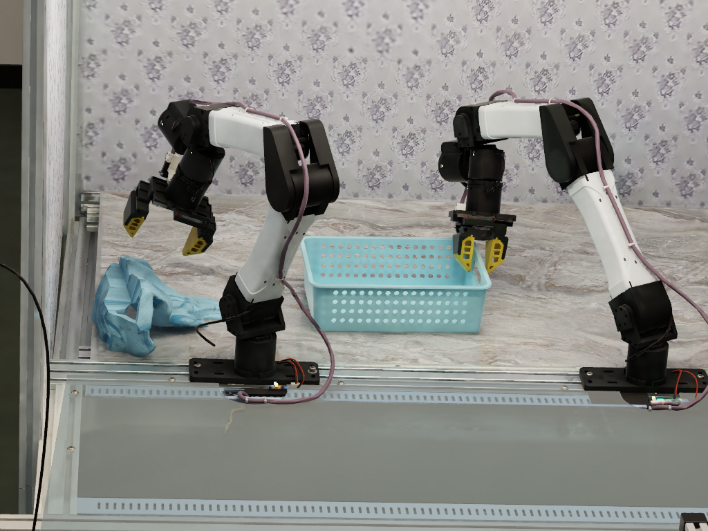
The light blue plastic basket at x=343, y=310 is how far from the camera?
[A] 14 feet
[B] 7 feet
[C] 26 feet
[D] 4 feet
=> A
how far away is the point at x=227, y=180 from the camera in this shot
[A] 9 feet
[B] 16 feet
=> B
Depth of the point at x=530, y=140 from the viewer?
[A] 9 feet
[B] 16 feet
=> B
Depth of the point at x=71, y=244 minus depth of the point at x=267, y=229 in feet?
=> 2 feet
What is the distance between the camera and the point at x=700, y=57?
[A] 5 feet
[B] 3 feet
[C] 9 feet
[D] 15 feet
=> D
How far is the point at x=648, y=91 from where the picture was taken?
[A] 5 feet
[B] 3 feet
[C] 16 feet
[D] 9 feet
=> C
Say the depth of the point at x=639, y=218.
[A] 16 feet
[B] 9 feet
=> A
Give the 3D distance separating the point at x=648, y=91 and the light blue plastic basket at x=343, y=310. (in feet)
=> 3 feet
